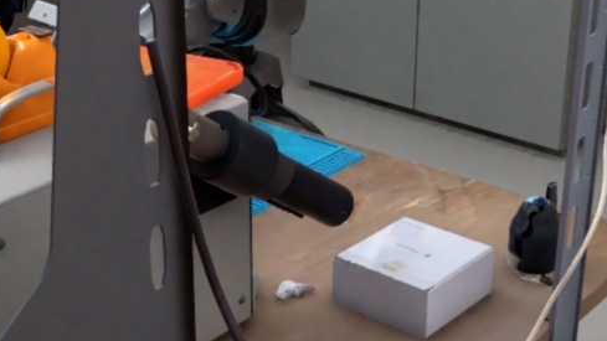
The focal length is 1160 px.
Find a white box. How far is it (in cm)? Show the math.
Pixel: (396, 272)
Endpoints: (342, 252), (479, 300)
Size in pixels = sqrt((479 - 342)**2 + (300 - 252)**2) = 145 px
True size ~ 10.6 cm
Depth = focal length * true size / size in pixels = 1160 * 10.6 / 145 = 84.8 cm
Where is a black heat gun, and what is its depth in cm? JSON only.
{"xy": [222, 140], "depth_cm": 67.5}
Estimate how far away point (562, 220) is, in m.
0.786
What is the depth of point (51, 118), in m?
0.705
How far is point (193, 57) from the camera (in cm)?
79.9
